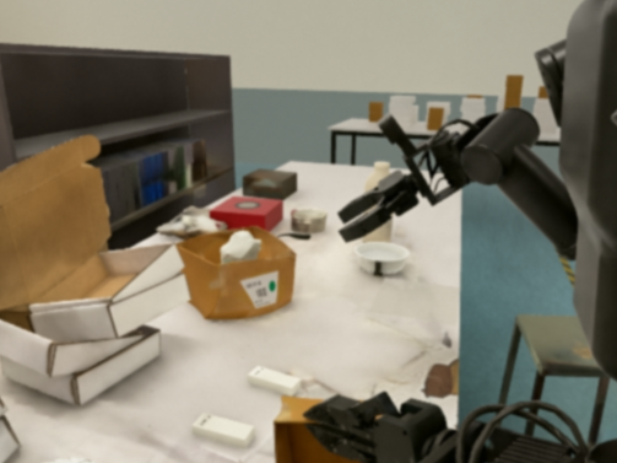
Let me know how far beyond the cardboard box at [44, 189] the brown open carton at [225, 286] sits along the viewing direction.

23.1cm

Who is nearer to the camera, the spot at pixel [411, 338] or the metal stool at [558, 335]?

The spot at pixel [411, 338]

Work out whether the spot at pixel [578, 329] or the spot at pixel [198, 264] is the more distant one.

The spot at pixel [578, 329]

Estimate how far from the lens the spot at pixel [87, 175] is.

103.3cm

